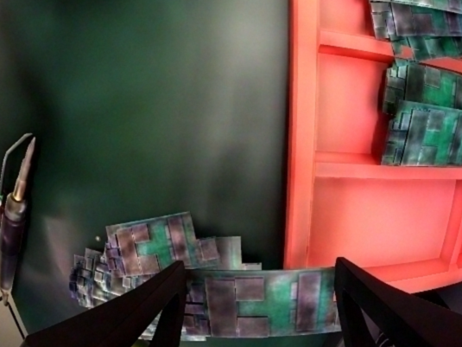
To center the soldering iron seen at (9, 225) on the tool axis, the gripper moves 19.3 cm left and 1.3 cm down.
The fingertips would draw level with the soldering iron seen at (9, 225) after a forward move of 3.3 cm.
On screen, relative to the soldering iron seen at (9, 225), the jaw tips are lower.
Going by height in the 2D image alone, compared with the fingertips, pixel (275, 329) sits lower.
